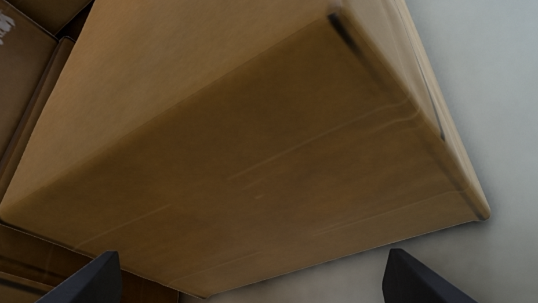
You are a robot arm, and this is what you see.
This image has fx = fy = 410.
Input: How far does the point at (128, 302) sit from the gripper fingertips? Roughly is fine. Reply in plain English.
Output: 10 cm.
